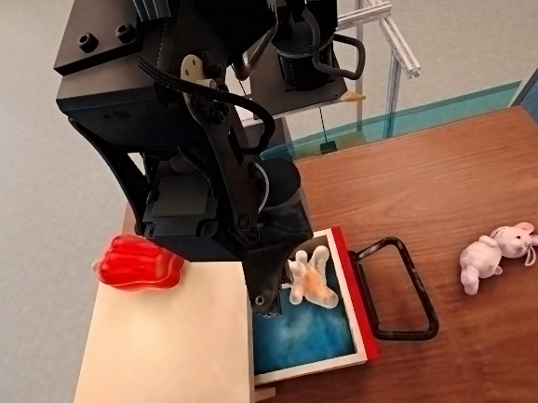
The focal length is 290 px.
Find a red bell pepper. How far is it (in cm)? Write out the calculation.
Position in the image: (162, 266)
Endpoints: (105, 252), (176, 284)
Size in the image = √((176 - 105)² + (284 - 252)²) = 78 px
Real size ≈ 6.3 cm
Distance from the camera = focal length · real size / size in the image = 290 · 6.3 / 78 = 23.4 cm
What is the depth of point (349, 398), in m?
0.280
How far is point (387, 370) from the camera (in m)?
0.285
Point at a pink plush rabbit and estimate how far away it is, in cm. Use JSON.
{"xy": [514, 246], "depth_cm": 28.2}
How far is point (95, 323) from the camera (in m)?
0.260
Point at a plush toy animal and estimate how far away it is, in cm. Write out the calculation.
Position in the image: (317, 294)
Endpoints: (302, 250), (311, 302)
Size in the image = √((311 - 302)² + (302 - 250)²) = 53 px
Real size ≈ 5.0 cm
Distance from the camera = focal length · real size / size in the image = 290 · 5.0 / 53 = 27.4 cm
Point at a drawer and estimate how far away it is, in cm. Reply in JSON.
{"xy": [358, 310], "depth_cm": 23.6}
